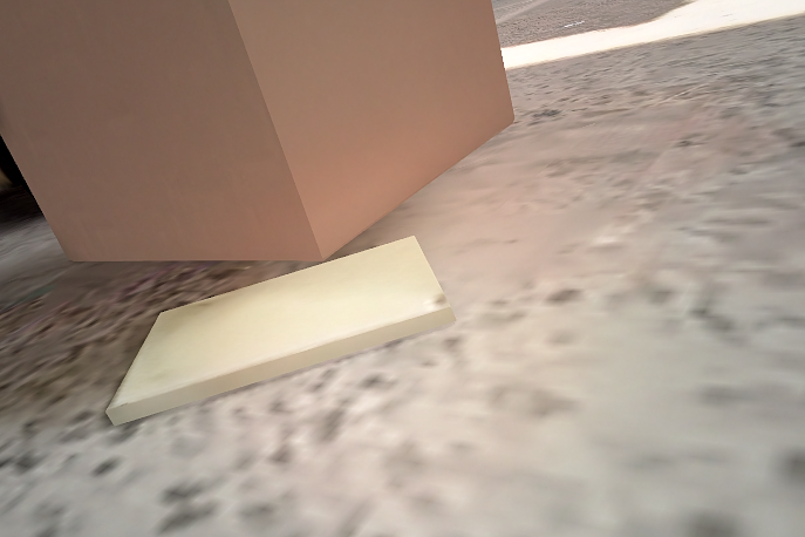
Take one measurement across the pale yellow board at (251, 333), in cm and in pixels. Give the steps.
Physical span ≈ 11.3 cm
Endpoints: (127, 372), (435, 277)
Span in the image = √((435 - 127)² + (372 - 277)²) = 322 px
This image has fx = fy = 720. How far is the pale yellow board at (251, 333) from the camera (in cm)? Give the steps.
Depth = focal length × physical span / span in the image = 720 × 11.3 / 322 = 25.3 cm
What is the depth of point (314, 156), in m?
0.31
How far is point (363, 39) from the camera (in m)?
0.33
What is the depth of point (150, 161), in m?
0.35
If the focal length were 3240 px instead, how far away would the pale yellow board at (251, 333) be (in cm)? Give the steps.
Depth = focal length × physical span / span in the image = 3240 × 11.3 / 322 = 113.7 cm
